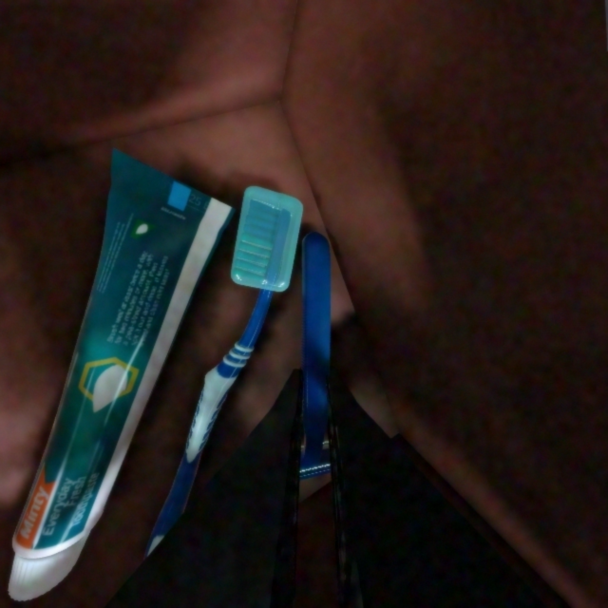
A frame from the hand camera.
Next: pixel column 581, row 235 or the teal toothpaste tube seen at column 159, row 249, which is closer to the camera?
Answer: pixel column 581, row 235
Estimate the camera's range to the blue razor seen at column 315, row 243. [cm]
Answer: 8.3 cm
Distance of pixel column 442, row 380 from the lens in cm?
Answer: 6.8 cm
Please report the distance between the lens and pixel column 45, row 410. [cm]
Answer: 7.4 cm
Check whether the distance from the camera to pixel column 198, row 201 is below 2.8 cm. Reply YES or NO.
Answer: NO
